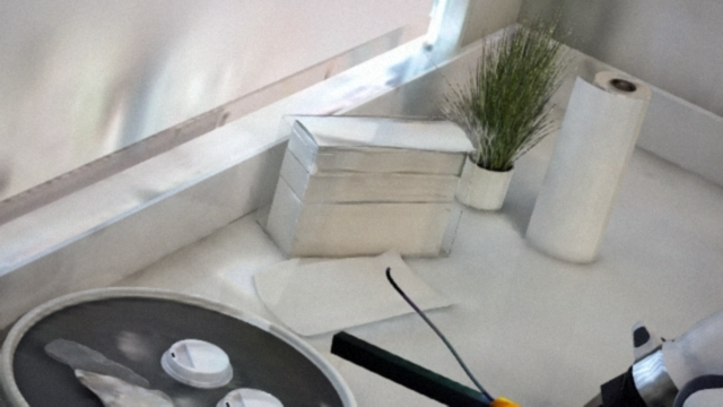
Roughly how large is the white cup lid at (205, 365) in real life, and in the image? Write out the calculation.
Physical span ≈ 9.1 cm
Endpoints: (162, 355), (232, 372)
Span in pixels = √((232 - 162)² + (372 - 355)²) = 72 px
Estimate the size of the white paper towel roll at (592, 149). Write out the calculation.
Physical span ≈ 29.5 cm
Endpoints: (557, 257), (618, 72)
Span in pixels = √((618 - 557)² + (257 - 72)²) = 195 px
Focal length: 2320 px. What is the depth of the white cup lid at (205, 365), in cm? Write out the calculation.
Distance from the camera = focal length × physical span / span in pixels = 2320 × 9.1 / 72 = 293.2 cm
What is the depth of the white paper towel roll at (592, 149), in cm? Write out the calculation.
Distance from the camera = focal length × physical span / span in pixels = 2320 × 29.5 / 195 = 351.0 cm
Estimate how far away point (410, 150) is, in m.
3.309
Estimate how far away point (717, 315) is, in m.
2.788
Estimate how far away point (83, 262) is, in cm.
301.7
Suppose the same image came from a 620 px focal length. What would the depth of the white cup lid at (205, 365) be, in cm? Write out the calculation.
Distance from the camera = focal length × physical span / span in pixels = 620 × 9.1 / 72 = 78.4 cm
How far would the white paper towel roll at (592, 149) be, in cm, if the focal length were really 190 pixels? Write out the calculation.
Distance from the camera = focal length × physical span / span in pixels = 190 × 29.5 / 195 = 28.7 cm
